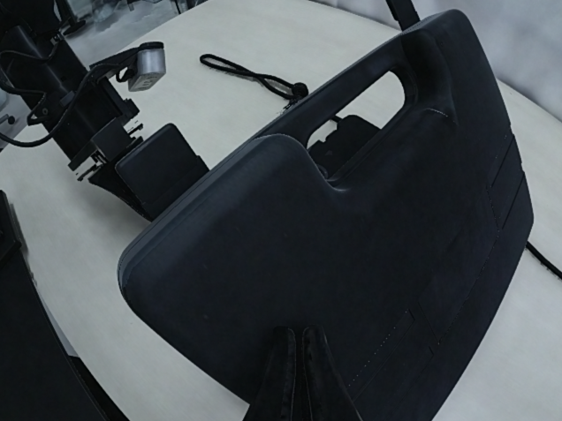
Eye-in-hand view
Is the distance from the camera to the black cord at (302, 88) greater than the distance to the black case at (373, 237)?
yes

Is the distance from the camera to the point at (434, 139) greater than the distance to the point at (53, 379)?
no

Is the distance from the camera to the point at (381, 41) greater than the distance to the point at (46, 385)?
yes

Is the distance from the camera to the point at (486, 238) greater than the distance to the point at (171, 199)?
yes

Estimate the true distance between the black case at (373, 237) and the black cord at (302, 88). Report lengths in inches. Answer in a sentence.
It's about 12.4 inches.

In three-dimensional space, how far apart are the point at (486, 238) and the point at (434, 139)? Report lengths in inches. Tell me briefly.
Best guess: 3.4 inches.

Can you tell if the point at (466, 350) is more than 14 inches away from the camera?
no

